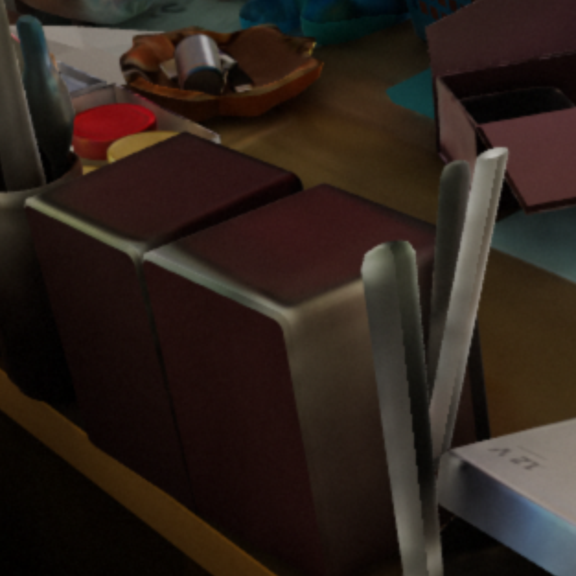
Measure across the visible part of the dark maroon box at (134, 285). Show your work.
Physical span ≈ 16.6 cm
Edge pixels: (87, 435), (185, 130)
Apparent span = sqrt((185 - 87)^2 + (435 - 130)^2) = 320 px
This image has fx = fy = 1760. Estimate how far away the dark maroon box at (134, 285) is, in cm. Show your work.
Distance from the camera = focal length * physical span / apparent span = 1760 * 16.6 / 320 = 91.3 cm
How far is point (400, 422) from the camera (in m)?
0.679
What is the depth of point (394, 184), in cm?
117.0
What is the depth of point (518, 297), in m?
1.026
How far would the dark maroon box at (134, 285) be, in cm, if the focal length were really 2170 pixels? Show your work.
Distance from the camera = focal length * physical span / apparent span = 2170 * 16.6 / 320 = 112.6 cm
